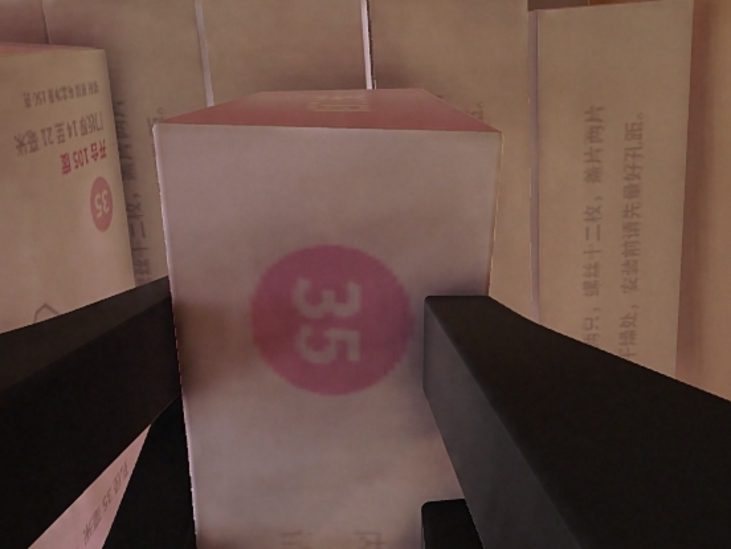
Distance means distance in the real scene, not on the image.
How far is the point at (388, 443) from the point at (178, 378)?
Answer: 2.1cm
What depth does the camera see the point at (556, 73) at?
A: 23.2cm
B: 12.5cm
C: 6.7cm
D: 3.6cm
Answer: B
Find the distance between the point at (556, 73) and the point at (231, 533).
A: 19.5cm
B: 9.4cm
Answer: B
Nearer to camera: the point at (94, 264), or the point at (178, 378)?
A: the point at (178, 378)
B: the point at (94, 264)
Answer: A
